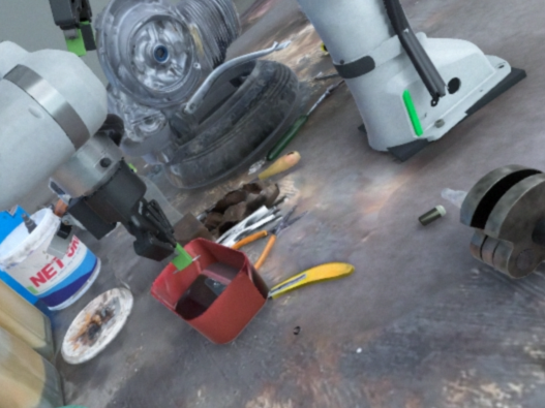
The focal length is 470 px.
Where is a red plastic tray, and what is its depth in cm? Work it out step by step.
Location: (219, 327)
Edge pixels: (186, 322), (242, 252)
Size in the image = sqrt((242 - 186)^2 + (322 - 252)^2) = 90 px
True size: about 12.9 cm
Depth = focal length * true size / size in the image = 470 * 12.9 / 90 = 67.4 cm
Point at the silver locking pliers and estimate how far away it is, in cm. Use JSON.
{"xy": [233, 233], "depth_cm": 86.2}
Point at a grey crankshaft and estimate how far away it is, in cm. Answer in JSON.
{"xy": [503, 208], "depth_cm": 41.1}
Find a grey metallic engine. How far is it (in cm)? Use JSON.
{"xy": [159, 51], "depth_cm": 104.3}
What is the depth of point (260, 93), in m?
1.047
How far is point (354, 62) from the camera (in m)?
0.679
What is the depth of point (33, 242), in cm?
107.5
